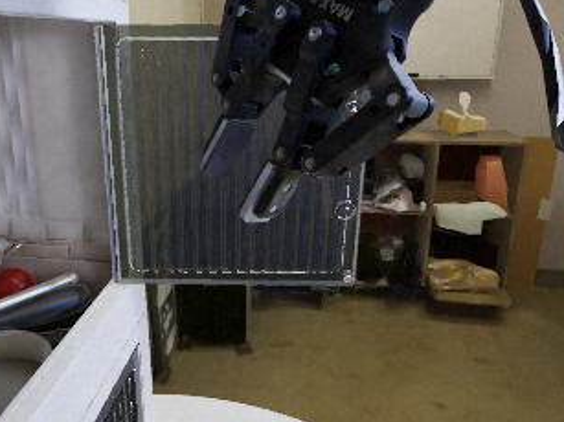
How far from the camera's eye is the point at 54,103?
39.2 cm

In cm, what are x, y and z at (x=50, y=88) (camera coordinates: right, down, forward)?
(-19.4, -10.3, 38.8)

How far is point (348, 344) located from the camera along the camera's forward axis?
215.3 centimetres

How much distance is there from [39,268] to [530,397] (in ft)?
6.310

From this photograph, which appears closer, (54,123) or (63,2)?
(63,2)

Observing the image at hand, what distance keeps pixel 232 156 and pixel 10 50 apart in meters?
0.240

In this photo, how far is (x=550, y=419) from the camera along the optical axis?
181.1 cm

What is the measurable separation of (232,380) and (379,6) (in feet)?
6.024

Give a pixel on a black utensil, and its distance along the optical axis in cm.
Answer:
(70, 299), 38.9 cm

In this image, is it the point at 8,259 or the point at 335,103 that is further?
the point at 8,259

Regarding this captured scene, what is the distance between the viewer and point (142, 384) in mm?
440

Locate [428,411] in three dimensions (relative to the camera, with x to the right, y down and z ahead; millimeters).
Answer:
(487, 682, 1801)

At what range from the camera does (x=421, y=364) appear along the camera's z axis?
2052mm

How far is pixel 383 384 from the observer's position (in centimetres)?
192.2

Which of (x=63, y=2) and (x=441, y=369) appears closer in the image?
(x=63, y=2)

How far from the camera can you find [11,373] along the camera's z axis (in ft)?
1.059

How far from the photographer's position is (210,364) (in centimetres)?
196.7

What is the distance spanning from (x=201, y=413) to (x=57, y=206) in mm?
410
